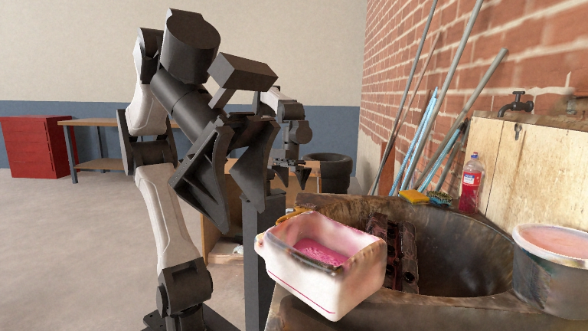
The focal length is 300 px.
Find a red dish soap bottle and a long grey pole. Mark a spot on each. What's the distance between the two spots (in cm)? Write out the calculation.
Red dish soap bottle: pixel (465, 201), depth ≈ 110.1 cm
Long grey pole: pixel (382, 162), depth ≈ 169.4 cm
Difference across the image ≈ 19.4 cm
Depth difference = 169.4 − 110.1 = 59.3 cm
Straight-line distance = √(difference across the image² + depth difference²) = √(19.4² + 59.3²) = 62.4 cm
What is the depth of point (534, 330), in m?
0.61
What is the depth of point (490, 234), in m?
0.99
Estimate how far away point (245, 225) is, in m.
1.33
